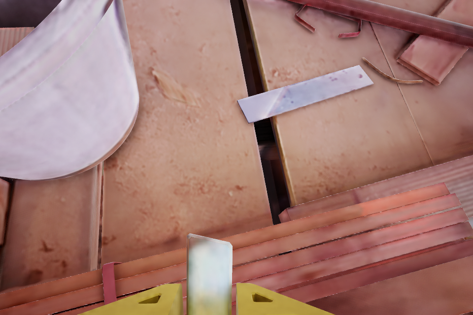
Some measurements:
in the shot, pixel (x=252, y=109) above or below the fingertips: above
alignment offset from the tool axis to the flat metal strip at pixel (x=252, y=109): right 41 mm; up 8 mm
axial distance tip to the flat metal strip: 316 mm
